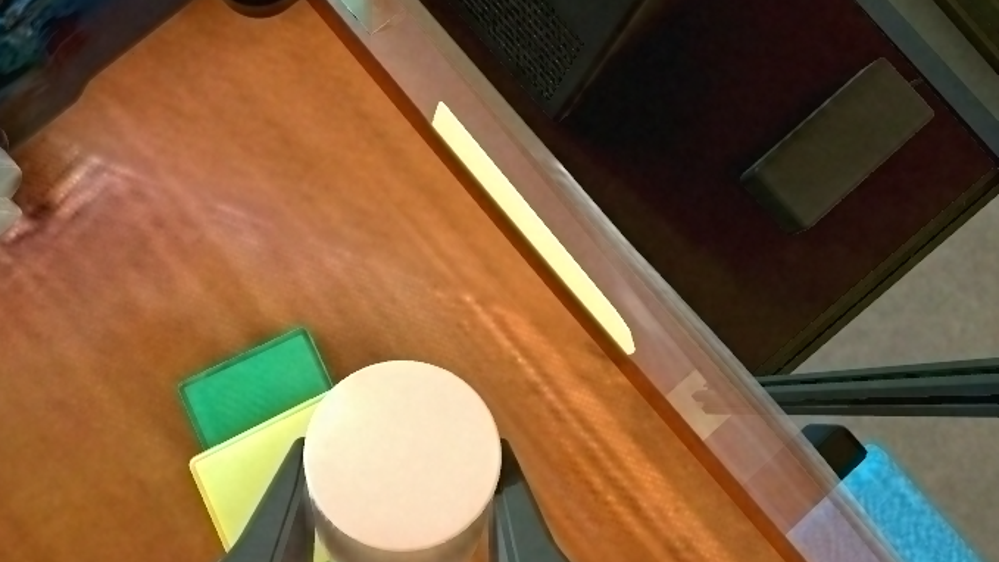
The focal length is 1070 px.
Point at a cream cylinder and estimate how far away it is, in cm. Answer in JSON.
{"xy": [389, 484], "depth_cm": 15.1}
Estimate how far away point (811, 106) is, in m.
0.832
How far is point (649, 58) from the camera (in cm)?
82.9
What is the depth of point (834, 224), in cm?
81.8
